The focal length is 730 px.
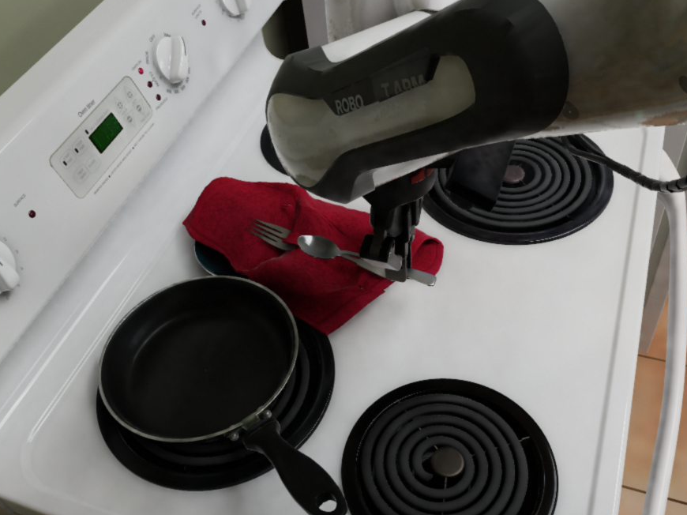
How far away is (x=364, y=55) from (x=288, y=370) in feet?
1.322

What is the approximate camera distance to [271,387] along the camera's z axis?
0.725 metres

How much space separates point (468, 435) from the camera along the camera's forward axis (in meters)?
0.672

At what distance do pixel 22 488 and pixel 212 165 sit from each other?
0.481 meters

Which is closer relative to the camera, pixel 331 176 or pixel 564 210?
pixel 331 176

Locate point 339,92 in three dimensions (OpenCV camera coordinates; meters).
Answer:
(-0.002, -0.086, 0.383)

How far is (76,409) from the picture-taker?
0.741 m

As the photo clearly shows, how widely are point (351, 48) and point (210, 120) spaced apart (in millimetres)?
626

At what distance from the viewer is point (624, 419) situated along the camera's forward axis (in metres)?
0.676

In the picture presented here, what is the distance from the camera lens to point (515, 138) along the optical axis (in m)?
0.312

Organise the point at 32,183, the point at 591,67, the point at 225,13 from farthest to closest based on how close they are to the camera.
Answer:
the point at 225,13 > the point at 32,183 > the point at 591,67

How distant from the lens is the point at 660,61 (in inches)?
10.03

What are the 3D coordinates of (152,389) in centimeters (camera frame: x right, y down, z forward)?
(-19.6, 13.5, 73.7)

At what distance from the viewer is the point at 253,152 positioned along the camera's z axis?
1008 mm

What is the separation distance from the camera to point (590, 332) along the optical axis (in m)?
0.752

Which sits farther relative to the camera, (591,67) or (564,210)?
(564,210)

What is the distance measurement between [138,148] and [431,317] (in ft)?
1.212

